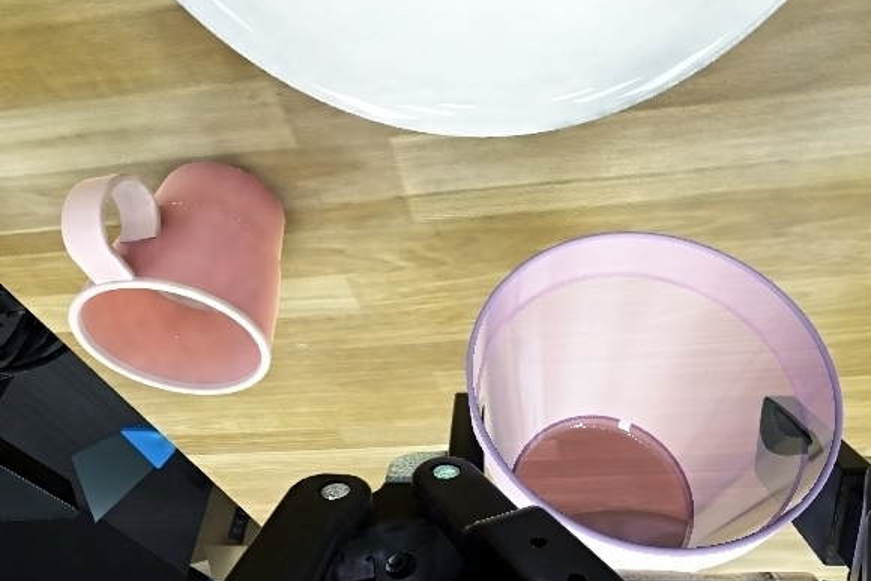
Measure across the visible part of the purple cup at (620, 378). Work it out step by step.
Actual size ≈ 7.6 cm
Opposite edges: (491, 294), (810, 501)
Apparent size = sqrt((810 - 491)^2 + (501 - 294)^2) = 380 px
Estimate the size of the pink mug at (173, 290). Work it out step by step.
Actual size ≈ 7.9 cm
Opposite edges: (173, 171), (173, 391)
Apparent size = 391 - 171 = 220 px
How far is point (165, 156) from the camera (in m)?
0.241
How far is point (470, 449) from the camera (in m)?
0.132
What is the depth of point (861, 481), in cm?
12.5
